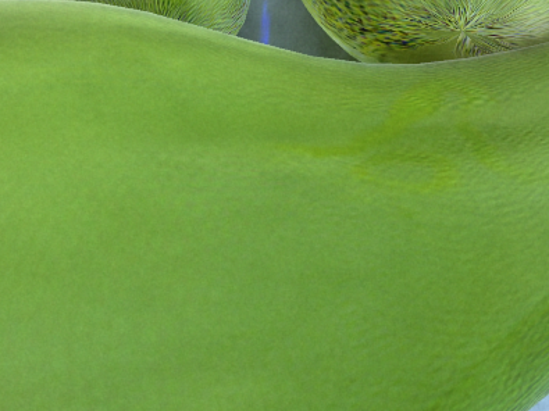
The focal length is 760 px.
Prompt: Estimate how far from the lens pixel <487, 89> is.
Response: I'd estimate 7.3 cm.

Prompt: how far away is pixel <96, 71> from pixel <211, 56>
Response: The distance is about 1.1 cm.

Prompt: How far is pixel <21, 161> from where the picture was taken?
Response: Around 5.5 cm.

